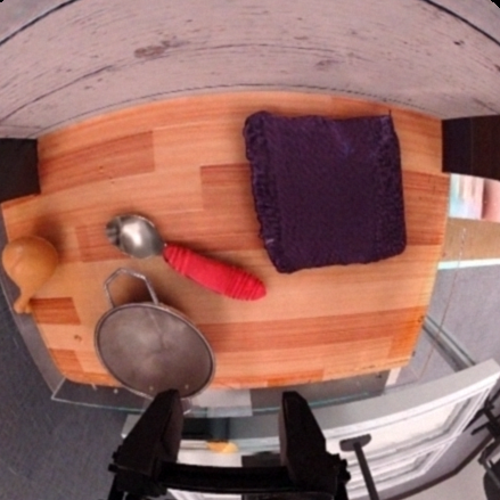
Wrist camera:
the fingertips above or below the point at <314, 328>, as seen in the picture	below
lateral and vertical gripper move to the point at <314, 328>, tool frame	0.067 metres to the right and 0.018 metres down
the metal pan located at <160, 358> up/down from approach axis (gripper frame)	0.048 metres down
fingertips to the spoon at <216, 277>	0.084 metres
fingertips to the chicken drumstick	0.175 metres
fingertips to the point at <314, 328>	0.114 metres
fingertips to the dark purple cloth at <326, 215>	0.129 metres
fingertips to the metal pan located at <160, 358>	0.119 metres
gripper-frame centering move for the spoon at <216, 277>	0.011 metres to the left and 0.038 metres up
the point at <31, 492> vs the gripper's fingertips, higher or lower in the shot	lower
